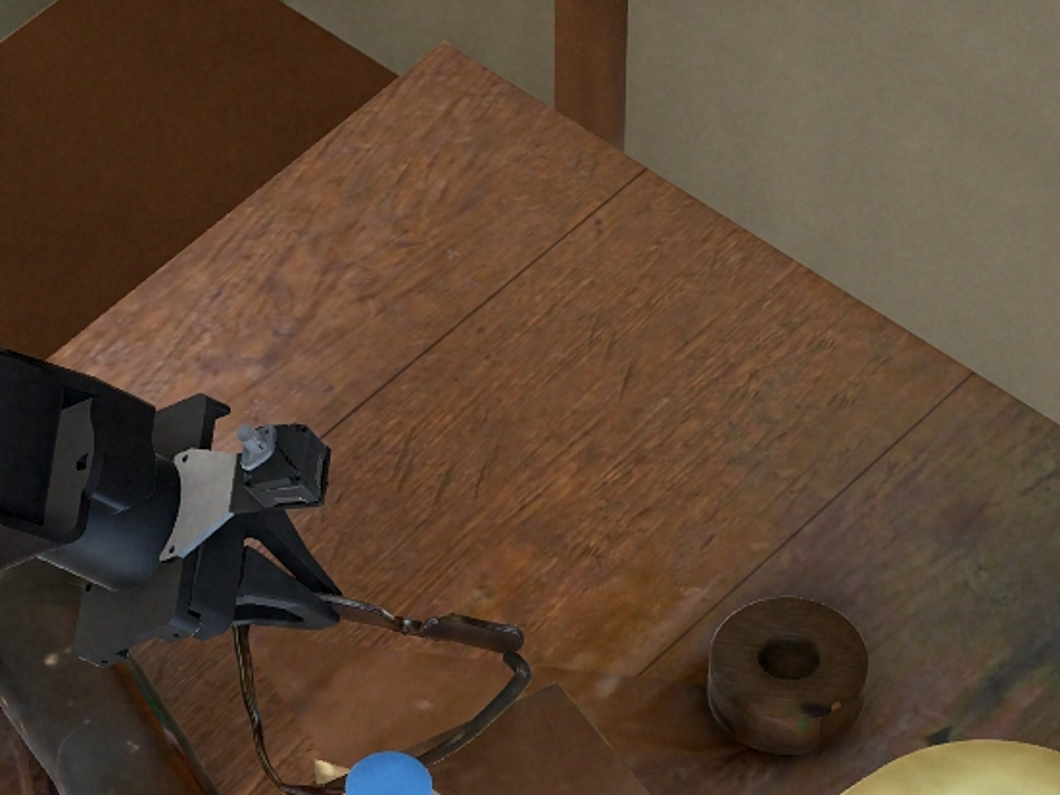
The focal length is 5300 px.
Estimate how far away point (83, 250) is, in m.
2.906
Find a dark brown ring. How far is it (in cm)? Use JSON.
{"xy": [767, 655], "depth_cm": 232.7}
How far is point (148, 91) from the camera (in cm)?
298.9
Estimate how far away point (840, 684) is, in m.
2.308
